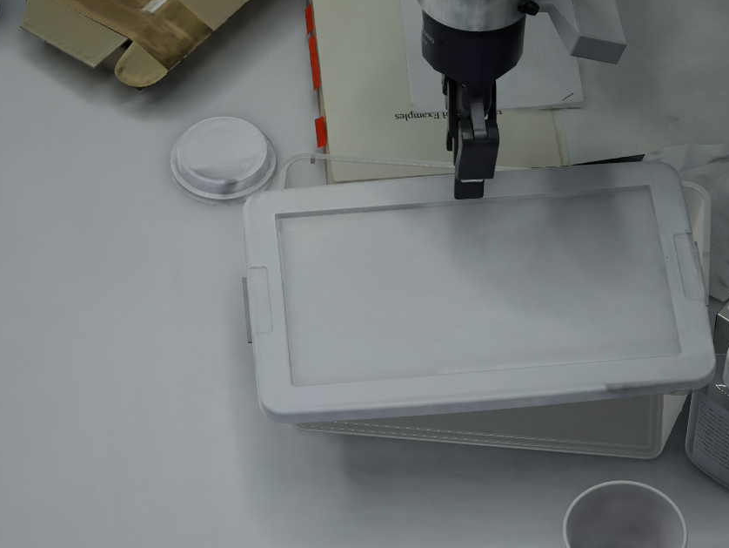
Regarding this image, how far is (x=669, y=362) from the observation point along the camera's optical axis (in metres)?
2.34

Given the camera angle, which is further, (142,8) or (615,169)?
(142,8)

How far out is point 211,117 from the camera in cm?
265.5

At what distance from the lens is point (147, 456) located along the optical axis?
2.44 meters

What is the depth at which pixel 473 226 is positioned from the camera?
7.958ft

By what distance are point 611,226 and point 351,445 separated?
25.8cm

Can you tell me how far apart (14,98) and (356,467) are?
0.47 metres

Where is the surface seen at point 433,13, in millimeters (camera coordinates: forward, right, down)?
(2257, 48, -182)

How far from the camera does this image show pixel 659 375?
2336mm

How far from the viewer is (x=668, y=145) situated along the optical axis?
2569 mm

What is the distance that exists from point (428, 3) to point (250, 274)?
10.59 inches

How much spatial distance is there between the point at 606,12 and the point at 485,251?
23.1 cm

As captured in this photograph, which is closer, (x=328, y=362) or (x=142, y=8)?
(x=328, y=362)

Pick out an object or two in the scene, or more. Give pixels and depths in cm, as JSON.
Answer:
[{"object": "white round lid", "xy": [205, 174], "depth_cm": 259.4}]

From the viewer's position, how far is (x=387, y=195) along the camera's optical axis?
2438 millimetres

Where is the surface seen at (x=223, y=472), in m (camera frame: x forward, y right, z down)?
(2.433, -0.107, 0.150)

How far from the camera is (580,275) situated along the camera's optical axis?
7.863 ft

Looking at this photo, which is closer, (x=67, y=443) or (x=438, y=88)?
(x=67, y=443)
